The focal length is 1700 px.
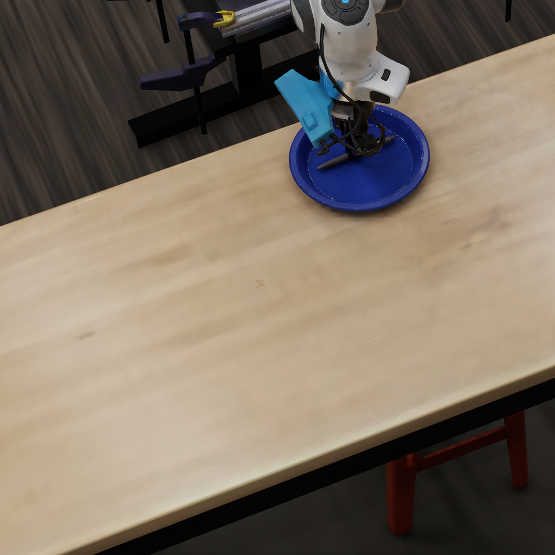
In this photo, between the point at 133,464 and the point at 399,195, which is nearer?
the point at 133,464

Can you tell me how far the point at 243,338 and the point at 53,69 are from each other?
191.3 centimetres

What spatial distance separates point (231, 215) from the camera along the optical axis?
8.705ft

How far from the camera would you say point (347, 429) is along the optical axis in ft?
7.90

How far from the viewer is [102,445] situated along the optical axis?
95.38 inches

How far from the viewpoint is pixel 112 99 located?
417.7 cm

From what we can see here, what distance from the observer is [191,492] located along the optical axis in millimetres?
2367

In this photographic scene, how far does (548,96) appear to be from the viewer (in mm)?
2751

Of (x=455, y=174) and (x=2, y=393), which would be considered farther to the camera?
(x=455, y=174)

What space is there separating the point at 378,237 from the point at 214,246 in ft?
0.83

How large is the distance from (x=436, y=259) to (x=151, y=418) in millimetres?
499

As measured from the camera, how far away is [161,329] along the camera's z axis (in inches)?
99.81

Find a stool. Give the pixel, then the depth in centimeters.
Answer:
(402, 466), 322.9 centimeters

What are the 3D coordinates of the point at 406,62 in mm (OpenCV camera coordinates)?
(317, -529, 4172)

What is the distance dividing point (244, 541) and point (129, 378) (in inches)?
40.87

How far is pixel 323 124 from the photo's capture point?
2.50 meters

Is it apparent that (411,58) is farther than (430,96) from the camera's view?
Yes

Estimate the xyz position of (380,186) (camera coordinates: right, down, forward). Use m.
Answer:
(0.161, -0.144, 2.664)
